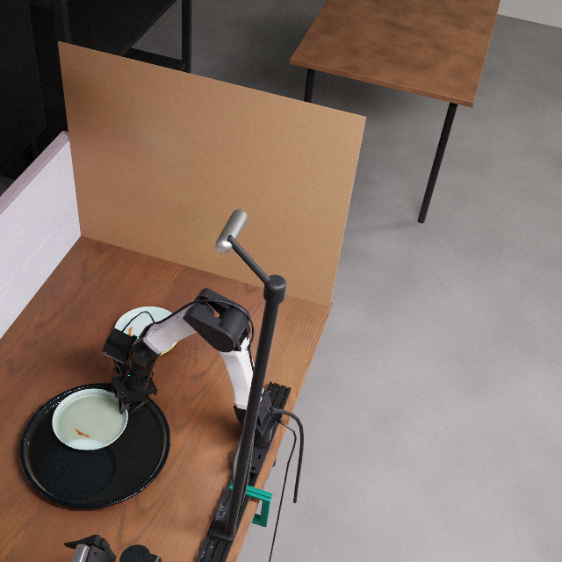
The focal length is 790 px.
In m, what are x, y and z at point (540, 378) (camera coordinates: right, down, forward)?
(1.057, 0.395, 3.215)

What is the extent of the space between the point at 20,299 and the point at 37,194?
30.4 cm

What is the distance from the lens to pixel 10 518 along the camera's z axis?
1.788 metres

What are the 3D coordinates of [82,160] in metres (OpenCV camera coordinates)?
(-0.570, -0.346, 2.261)

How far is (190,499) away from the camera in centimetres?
186.2

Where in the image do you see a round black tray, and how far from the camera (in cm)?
[92, 474], 188.2 cm

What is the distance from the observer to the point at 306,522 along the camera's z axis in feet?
8.746

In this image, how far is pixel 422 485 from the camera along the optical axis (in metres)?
2.810

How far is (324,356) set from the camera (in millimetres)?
3194

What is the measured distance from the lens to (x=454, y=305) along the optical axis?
3.471m

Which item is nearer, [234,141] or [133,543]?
[133,543]

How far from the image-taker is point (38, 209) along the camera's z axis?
2.160 metres

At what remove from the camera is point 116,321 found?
2235 millimetres

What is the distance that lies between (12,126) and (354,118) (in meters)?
1.384

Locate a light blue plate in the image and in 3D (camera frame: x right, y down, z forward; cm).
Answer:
(82, 443), at (-48.5, 39.9, 193.5)

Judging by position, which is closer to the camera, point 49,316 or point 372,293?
point 49,316

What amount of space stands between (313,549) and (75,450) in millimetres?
1022

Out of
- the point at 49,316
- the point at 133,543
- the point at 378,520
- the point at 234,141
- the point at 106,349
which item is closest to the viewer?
the point at 133,543

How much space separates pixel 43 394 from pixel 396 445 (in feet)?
4.593
